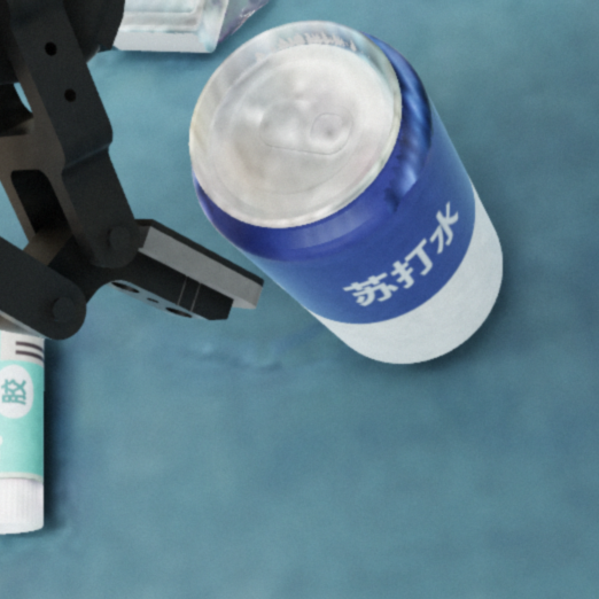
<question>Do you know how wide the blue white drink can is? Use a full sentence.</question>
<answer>The width across the blue white drink can works out to 6.2 cm.</answer>
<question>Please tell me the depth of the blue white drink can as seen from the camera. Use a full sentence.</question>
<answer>From the look of it, the blue white drink can is 24.5 cm from the camera.</answer>
